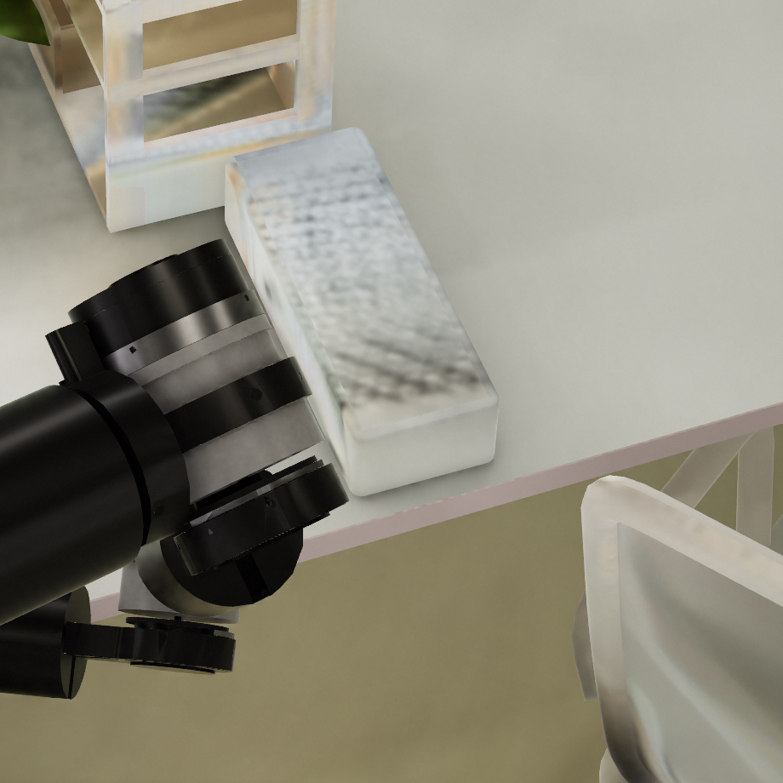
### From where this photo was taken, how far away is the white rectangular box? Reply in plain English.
I'd estimate 283 centimeters.

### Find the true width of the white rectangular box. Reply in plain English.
12 centimeters wide.

